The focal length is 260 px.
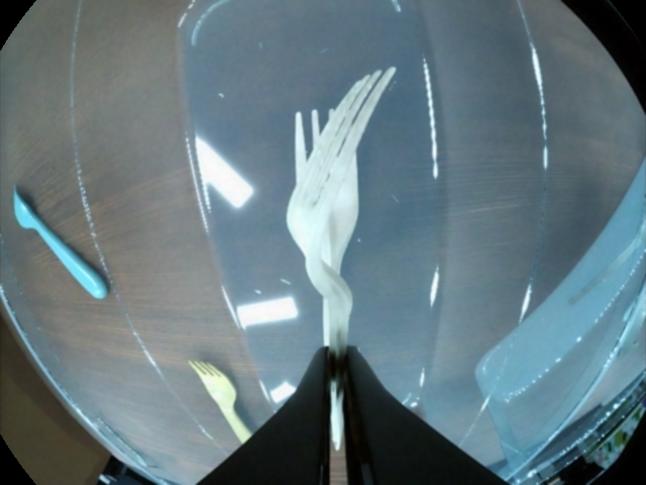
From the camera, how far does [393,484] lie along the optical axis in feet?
0.08

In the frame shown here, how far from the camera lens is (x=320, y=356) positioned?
82 millimetres

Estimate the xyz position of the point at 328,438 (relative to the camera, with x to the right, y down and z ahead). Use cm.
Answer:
(0.2, 6.3, 6.7)

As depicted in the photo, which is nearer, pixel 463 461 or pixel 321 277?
pixel 463 461

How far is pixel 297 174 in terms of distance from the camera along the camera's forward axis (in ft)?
0.33

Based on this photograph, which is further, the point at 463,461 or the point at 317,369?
the point at 317,369

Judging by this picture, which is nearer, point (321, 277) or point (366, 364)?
point (321, 277)

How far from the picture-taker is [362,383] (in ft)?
0.20

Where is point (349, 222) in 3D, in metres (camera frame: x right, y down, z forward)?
(0.012, -0.008, 0.111)

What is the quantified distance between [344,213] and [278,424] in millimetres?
87

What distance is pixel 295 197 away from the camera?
0.07 metres

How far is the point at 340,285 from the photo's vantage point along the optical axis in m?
0.07

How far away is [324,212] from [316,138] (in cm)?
5.4

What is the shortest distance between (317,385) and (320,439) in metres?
0.02

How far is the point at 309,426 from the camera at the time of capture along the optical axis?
4.2cm

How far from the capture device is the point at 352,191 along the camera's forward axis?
0.355 feet

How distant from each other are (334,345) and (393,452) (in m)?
0.05
